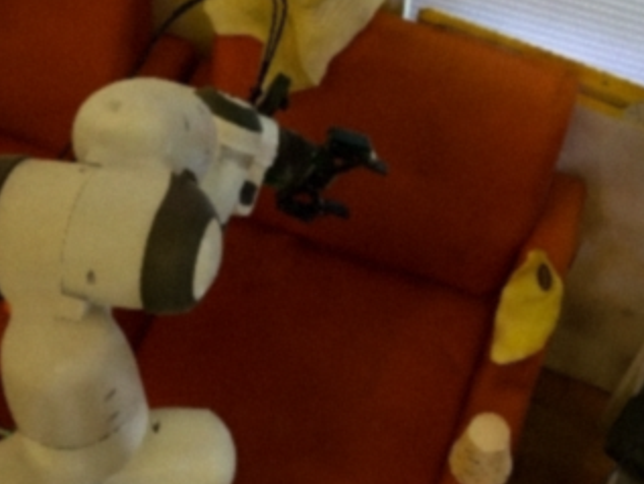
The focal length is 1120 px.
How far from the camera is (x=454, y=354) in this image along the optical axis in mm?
1932

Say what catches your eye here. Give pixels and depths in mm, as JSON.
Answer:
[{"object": "yellow banana plush", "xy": [533, 285], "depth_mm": 1738}, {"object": "white paper cup", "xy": [478, 446], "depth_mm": 1521}]

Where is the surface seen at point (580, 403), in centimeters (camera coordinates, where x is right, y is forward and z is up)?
(55.0, 239.6, -34.3)

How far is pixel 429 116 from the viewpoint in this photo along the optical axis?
5.766 feet

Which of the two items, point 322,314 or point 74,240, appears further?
point 322,314

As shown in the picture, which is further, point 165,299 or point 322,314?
point 322,314

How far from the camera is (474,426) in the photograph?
1.54m

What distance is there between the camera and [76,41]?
189.7 centimetres

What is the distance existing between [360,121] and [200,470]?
2.654 feet

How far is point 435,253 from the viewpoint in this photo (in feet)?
6.26

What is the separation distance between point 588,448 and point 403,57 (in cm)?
103.4

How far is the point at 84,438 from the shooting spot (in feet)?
3.15

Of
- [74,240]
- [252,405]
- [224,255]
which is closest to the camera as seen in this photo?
[74,240]

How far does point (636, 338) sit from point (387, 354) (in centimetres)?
59.5

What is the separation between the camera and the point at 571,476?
2.33 m

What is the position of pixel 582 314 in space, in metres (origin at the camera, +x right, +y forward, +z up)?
(0.519, 2.230, -0.144)

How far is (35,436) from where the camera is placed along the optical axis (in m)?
0.96

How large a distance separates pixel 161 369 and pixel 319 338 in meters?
0.27
